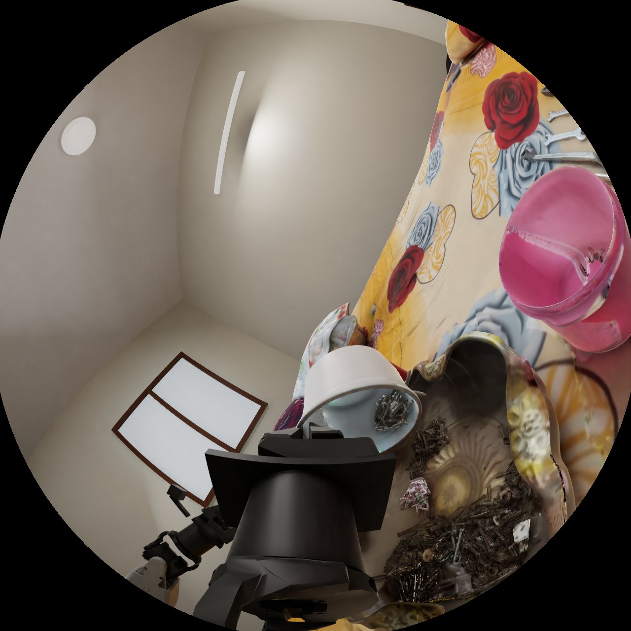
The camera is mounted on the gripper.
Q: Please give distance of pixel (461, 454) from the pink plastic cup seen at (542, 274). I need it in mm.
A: 193 millimeters
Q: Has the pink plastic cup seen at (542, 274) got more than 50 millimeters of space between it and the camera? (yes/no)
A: yes
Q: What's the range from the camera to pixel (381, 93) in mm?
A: 945 millimeters
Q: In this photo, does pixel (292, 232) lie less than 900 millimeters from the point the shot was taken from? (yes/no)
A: no
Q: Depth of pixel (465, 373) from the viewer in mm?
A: 203 millimeters
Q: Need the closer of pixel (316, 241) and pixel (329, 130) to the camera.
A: pixel (329, 130)
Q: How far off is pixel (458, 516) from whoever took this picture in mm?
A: 114 millimeters
